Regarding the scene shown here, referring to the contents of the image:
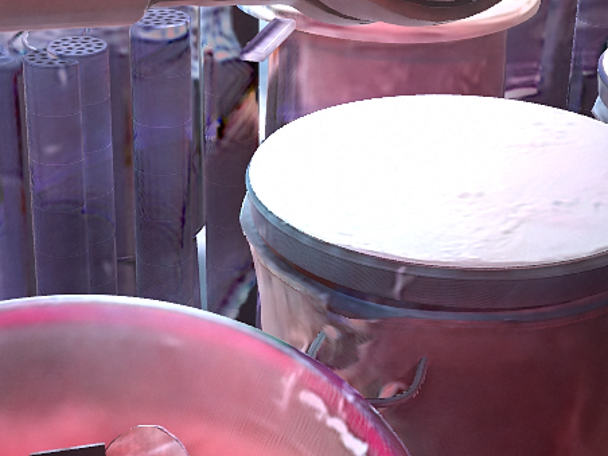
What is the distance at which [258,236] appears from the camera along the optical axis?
44.68 inches

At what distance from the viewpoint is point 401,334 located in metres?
1.030

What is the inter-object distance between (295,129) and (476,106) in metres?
0.199

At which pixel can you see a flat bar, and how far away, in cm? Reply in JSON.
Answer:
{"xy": [256, 47], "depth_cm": 140.8}

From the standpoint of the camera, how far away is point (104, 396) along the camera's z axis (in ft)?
3.611

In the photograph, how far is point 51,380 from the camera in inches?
43.00

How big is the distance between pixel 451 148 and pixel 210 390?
0.334 m

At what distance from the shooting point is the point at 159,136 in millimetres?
1842

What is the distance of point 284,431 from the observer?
1055 millimetres

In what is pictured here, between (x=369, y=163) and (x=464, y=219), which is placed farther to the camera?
(x=369, y=163)

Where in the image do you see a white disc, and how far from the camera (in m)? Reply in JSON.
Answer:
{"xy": [375, 191], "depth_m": 1.115}

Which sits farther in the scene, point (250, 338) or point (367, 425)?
point (250, 338)

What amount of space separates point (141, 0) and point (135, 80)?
1333 millimetres

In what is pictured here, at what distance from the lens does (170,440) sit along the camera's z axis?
3.340 ft

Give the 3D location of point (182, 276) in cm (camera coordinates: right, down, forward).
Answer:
(-19.3, 7.7, 196.0)

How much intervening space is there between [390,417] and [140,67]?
88.9cm

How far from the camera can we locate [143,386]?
43.30 inches

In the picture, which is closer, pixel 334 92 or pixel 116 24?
pixel 116 24

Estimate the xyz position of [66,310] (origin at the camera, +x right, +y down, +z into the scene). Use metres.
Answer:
(-0.209, 0.072, 1.087)
